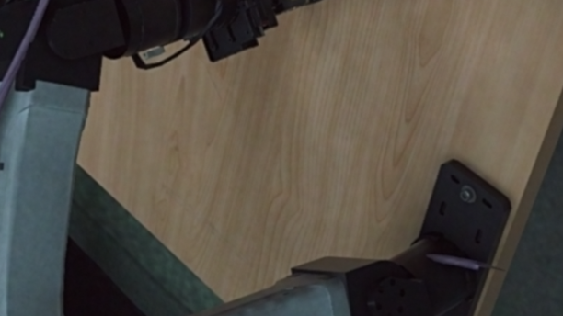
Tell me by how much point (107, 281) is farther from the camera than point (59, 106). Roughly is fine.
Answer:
156 cm.
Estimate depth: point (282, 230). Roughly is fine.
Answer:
133 cm.
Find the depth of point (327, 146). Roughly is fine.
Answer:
123 cm.
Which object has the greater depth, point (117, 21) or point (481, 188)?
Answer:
Point (481, 188).
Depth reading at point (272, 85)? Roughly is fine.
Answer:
126 cm.
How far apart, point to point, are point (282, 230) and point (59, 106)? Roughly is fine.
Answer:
49 cm.
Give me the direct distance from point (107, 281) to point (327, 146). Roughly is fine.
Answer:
129 cm.
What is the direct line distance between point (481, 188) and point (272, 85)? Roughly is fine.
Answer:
26 cm.
